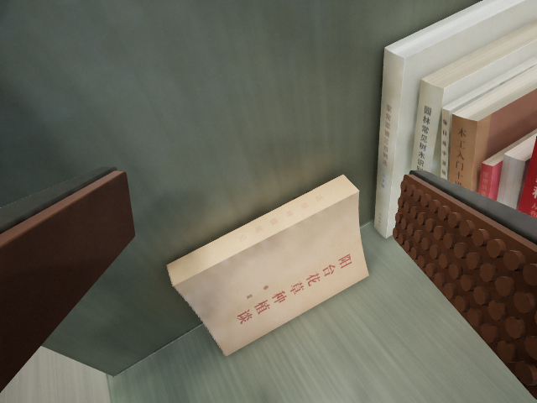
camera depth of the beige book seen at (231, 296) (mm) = 340
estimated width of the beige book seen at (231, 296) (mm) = 208
